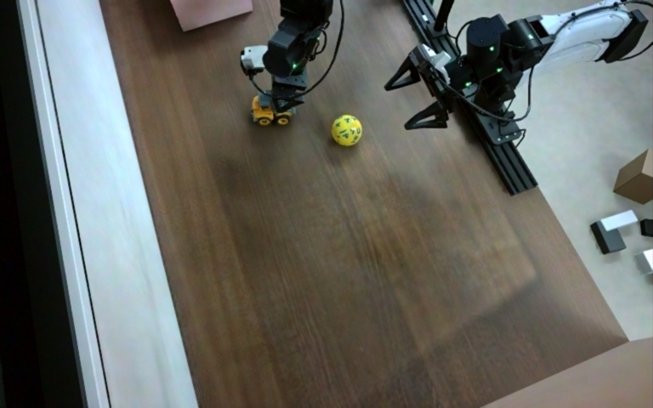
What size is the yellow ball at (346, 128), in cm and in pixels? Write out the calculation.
Actual span: about 6.4 cm
Edge pixels: (346, 115), (346, 145)
Span in the image = 145 - 115 = 30 px
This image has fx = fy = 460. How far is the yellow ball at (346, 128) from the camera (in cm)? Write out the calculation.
Depth = focal length * actual span / span in the image = 460 * 6.4 / 30 = 98.1 cm
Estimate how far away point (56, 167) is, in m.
0.596
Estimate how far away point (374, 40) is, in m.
1.144
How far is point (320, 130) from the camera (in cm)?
105.0
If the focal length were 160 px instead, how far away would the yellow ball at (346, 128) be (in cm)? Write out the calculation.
Depth = focal length * actual span / span in the image = 160 * 6.4 / 30 = 34.1 cm
